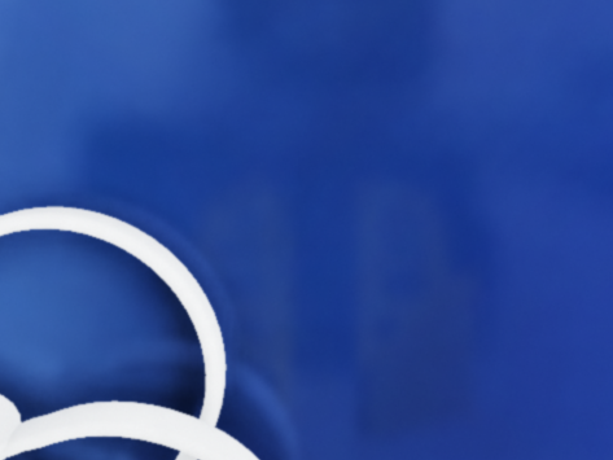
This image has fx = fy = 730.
Quick one: depth of the spot at pixel <191, 237> (cm)?
Answer: approx. 10.1 cm
If I'm looking through this camera, how far away is the spot at pixel <586, 331> (cm)?
Answer: approx. 10.3 cm
Give me the depth of the spot at pixel <271, 249>. (in cm)
Answer: approx. 10.1 cm
What's the length of the vector from the spot at pixel <271, 249> to the spot at pixel <191, 237> (cm)?
Answer: approx. 1.1 cm
What's the length of the vector from the spot at pixel <1, 401> to the spot at pixel <114, 36> (cm)?
Answer: approx. 5.4 cm
